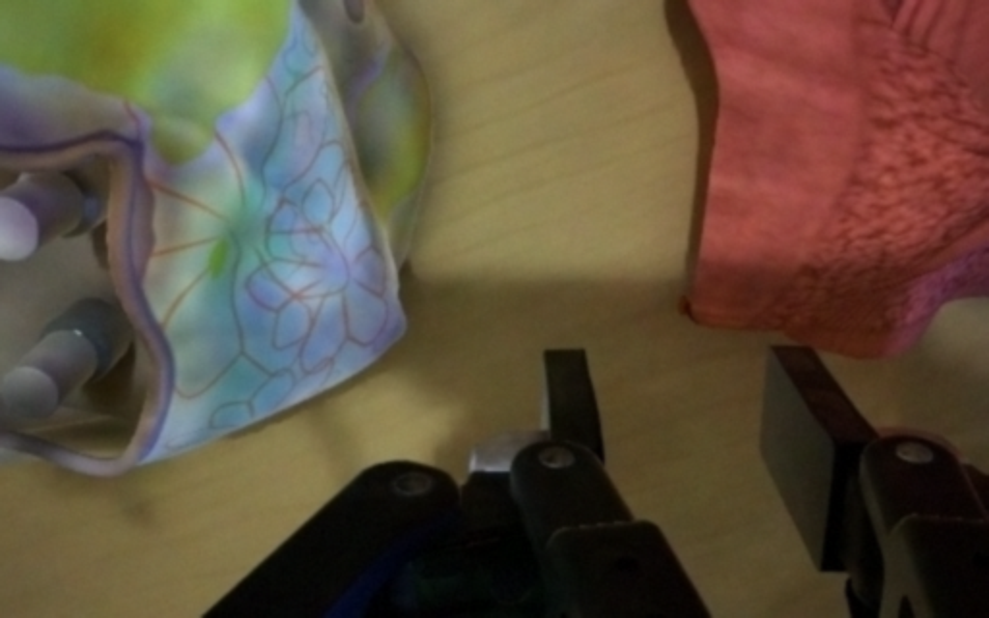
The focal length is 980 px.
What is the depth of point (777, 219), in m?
0.262
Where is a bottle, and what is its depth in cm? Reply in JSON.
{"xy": [68, 356], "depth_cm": 24.5}
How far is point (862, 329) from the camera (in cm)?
26.2
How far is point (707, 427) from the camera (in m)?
0.335
